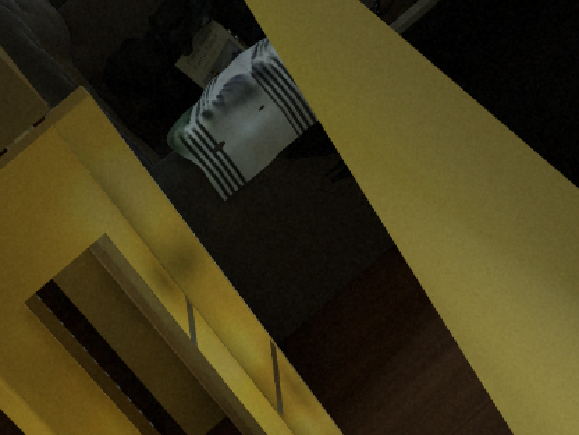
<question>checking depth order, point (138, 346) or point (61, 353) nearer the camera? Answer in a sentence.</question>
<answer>Point (61, 353) is closer to the camera.</answer>
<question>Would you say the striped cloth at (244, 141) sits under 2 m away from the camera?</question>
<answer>No.</answer>
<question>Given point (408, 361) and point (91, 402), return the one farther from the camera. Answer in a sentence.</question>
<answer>Point (408, 361), it's more distant.</answer>
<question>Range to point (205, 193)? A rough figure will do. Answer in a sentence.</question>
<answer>I'd estimate 4.5 m.</answer>
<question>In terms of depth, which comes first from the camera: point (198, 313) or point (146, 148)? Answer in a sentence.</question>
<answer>Point (198, 313) is closer.</answer>
